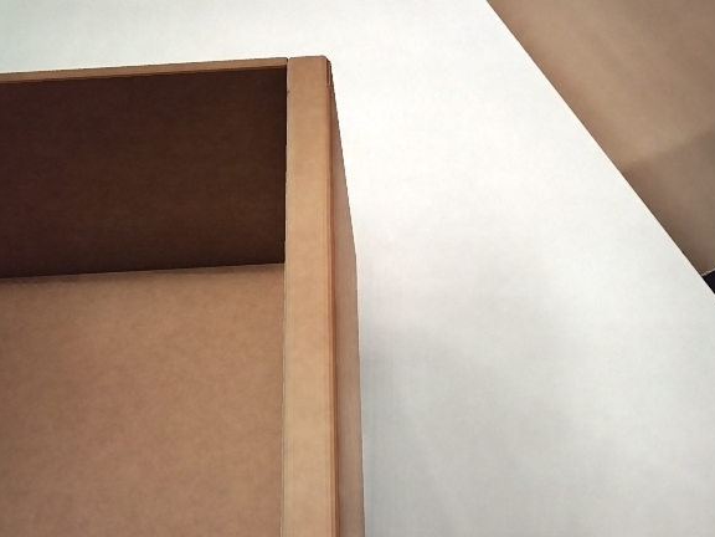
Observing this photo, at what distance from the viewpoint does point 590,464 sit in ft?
0.55

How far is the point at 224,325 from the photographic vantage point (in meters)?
0.17

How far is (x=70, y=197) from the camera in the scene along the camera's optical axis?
15.2 centimetres

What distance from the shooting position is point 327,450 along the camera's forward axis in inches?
3.72

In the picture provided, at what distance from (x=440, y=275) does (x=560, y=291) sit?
0.03m

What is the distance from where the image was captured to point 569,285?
0.19 meters

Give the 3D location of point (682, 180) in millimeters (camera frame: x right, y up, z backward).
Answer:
(420, 113, -1089)

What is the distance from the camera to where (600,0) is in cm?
125.4

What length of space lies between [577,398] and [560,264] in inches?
1.26

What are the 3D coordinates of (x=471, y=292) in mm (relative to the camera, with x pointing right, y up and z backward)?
(25, -5, -188)

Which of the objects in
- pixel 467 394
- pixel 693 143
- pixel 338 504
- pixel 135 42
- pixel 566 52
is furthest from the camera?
pixel 566 52

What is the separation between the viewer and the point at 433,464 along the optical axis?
6.66 inches

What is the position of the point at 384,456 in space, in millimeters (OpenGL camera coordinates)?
(5, -38, -171)

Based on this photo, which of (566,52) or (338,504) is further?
(566,52)

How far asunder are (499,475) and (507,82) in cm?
10.2

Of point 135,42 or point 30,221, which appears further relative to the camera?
point 135,42

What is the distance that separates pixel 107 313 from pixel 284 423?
0.09 meters

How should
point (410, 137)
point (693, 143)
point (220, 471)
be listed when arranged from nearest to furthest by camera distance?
point (220, 471) < point (410, 137) < point (693, 143)

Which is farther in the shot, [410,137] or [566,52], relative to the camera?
[566,52]

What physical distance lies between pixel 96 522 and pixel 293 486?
7.3cm

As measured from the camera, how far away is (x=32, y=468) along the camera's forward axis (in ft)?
0.51

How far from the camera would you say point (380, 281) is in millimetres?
190

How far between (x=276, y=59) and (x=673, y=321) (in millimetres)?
107
